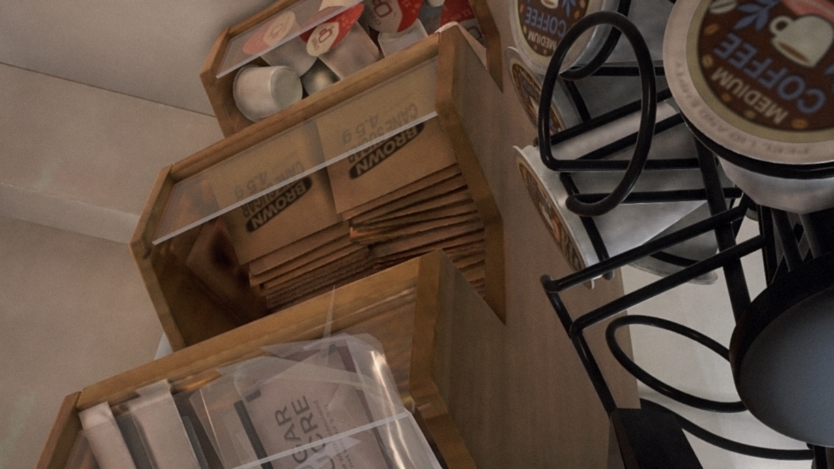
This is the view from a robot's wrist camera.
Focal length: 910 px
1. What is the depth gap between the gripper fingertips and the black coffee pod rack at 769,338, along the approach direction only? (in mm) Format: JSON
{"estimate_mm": 36}
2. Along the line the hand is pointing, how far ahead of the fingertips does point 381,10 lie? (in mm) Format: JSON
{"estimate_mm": 349}
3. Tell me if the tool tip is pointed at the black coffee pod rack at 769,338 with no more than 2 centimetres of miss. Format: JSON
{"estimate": false}
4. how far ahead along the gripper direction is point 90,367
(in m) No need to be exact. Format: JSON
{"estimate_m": 0.28}
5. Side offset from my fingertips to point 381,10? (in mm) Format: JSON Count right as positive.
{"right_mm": -74}
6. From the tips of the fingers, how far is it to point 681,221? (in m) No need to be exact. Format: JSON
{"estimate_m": 0.16}
